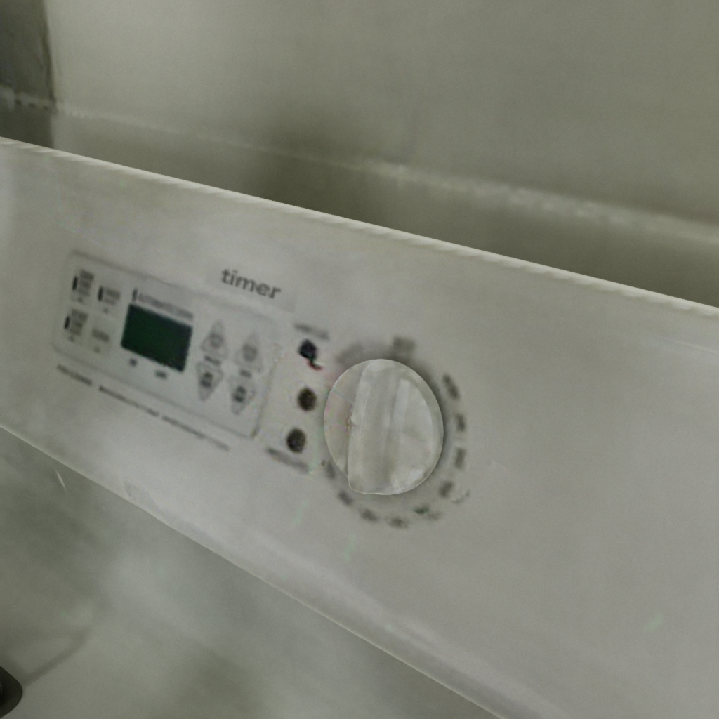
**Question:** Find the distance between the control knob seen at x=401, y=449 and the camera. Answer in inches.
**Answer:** 11.5 inches

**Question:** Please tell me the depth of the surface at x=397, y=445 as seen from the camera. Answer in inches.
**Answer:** 11.5 inches

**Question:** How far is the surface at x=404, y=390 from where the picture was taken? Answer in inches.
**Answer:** 11.4 inches

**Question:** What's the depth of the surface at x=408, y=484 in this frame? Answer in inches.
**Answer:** 11.5 inches

